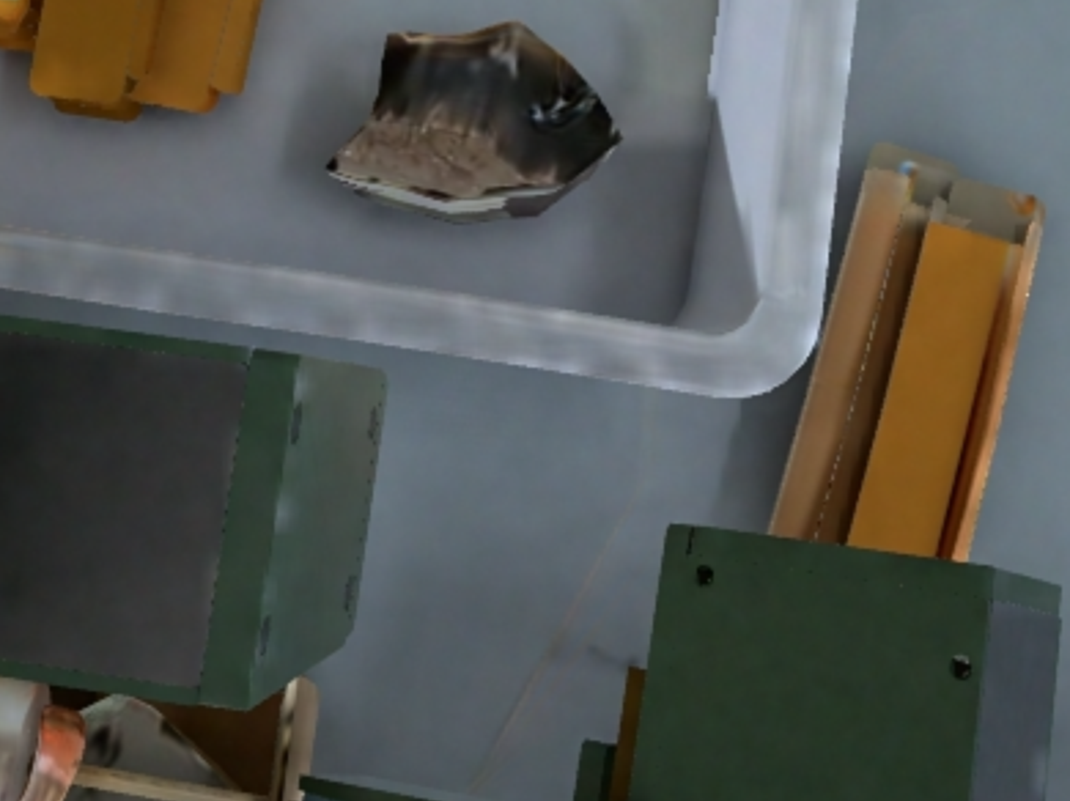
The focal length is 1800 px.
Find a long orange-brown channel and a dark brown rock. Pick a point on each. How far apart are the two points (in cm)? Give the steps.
Long orange-brown channel: at (964, 294), depth ≈ 47.6 cm
Dark brown rock: at (459, 105), depth ≈ 46.2 cm
Offset in the image plane ≈ 14.2 cm
Depth offset = 47.6 - 46.2 = 1.4 cm
Total distance = √(offset in the image plane² + depth offset²) = √(14.2² + 1.4²) = 14.3 cm
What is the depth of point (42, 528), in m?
0.22
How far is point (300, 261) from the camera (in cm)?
51.3
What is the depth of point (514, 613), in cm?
49.4
